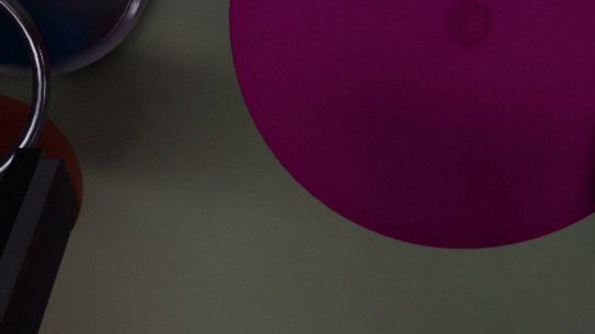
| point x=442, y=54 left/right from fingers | 16 mm right |
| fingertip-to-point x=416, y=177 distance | 19 mm |
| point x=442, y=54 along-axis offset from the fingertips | 21 mm |
